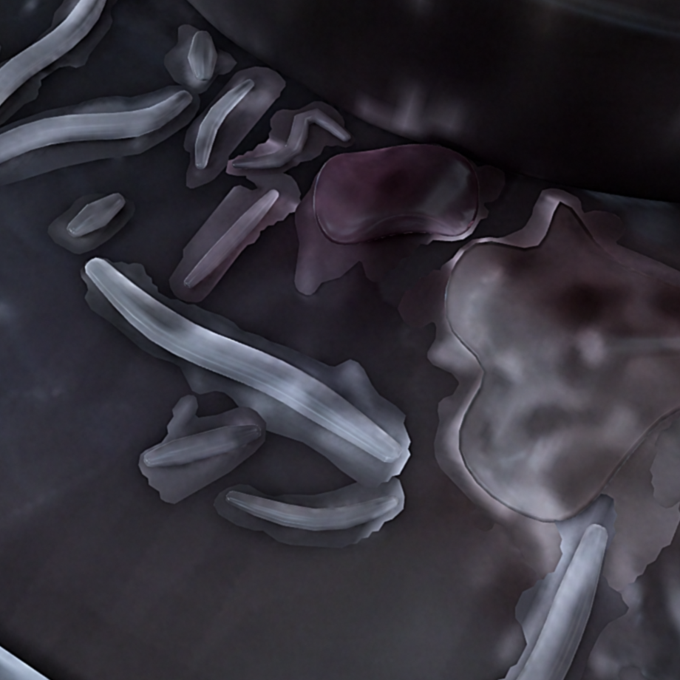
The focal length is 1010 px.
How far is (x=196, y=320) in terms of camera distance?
22.1 cm

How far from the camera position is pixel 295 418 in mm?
212

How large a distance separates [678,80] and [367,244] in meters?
0.076

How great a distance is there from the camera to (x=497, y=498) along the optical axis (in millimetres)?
208

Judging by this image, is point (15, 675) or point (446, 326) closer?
point (15, 675)

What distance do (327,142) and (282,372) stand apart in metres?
0.067

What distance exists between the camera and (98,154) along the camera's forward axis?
0.240 metres

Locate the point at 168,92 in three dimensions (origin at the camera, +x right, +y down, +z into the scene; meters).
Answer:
(-0.043, -0.062, 0.252)

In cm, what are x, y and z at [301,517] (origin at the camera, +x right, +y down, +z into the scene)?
(-0.8, 3.5, 19.9)

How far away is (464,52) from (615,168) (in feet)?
0.153

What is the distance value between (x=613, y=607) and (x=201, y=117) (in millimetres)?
147

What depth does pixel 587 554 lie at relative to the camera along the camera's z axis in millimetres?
199

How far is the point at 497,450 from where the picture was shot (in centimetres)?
21.1

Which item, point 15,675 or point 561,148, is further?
point 561,148

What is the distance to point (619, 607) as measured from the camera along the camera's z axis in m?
0.199

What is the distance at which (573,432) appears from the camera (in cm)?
21.0

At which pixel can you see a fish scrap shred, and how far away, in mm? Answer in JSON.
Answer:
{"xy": [375, 449], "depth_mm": 206}

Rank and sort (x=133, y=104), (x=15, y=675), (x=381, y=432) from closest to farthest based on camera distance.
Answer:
(x=15, y=675) → (x=381, y=432) → (x=133, y=104)
